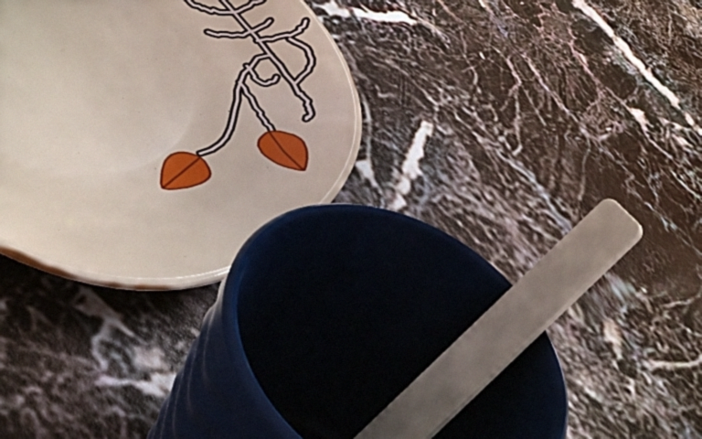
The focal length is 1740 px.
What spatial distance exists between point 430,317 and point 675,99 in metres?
0.27

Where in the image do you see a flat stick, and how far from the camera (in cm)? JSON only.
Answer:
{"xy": [419, 421], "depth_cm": 43.4}

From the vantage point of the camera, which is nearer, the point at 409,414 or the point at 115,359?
the point at 409,414

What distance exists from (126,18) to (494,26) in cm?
16.2

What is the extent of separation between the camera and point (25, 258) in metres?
0.47

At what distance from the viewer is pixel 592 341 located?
0.57m

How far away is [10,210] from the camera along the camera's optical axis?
1.603 feet

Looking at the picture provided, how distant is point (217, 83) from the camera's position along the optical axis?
56.7 centimetres

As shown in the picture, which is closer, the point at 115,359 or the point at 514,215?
the point at 115,359

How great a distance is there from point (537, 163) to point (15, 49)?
0.634 feet

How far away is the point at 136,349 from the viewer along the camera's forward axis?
491mm

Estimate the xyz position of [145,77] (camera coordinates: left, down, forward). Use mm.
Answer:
(65, -45, 556)

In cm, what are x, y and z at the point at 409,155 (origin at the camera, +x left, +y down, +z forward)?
(-2.0, -2.2, 59.7)

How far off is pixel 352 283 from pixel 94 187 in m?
0.10

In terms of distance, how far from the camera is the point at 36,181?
1.660 ft

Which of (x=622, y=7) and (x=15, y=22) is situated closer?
(x=15, y=22)

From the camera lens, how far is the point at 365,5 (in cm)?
64.3

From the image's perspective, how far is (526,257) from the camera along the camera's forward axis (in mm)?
588
